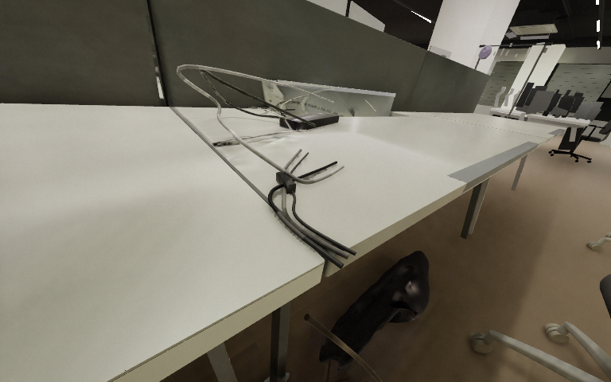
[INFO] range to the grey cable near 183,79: 34.8 cm
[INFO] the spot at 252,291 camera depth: 14.2 cm
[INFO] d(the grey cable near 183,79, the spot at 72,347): 37.0 cm
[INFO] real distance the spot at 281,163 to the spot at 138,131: 31.0 cm
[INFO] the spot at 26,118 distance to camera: 41.1 cm
